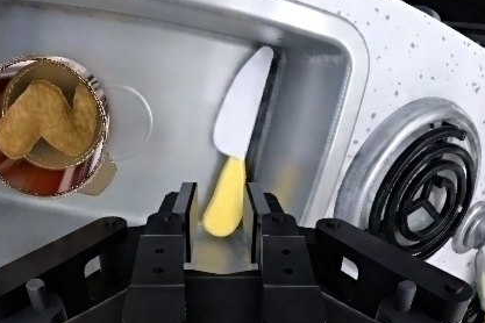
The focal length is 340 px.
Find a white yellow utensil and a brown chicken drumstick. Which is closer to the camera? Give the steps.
White yellow utensil: pixel (243, 105), depth ≈ 22.0 cm
Brown chicken drumstick: pixel (38, 105), depth ≈ 17.8 cm
Depths: 17.8 < 22.0
Answer: brown chicken drumstick
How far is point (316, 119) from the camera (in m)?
0.183
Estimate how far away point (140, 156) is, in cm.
22.7
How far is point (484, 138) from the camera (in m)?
0.205
